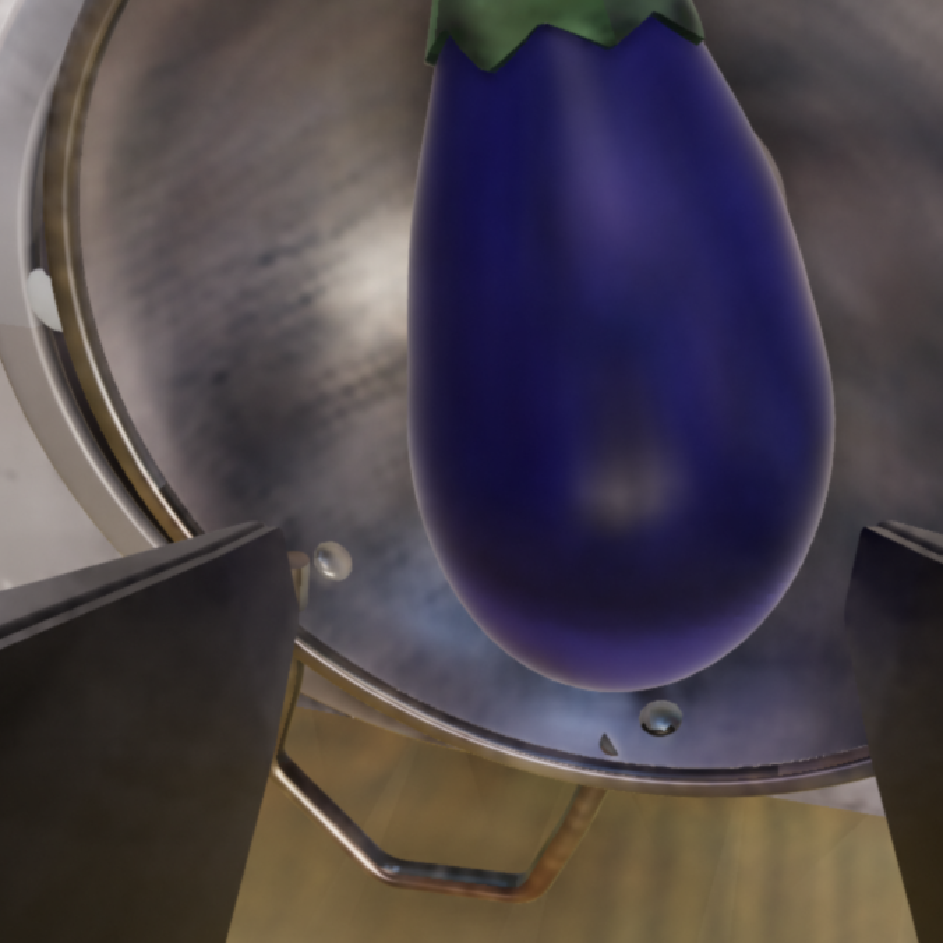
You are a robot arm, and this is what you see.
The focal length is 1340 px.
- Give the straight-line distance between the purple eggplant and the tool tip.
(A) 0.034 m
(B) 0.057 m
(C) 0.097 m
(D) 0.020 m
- (A) 0.034 m
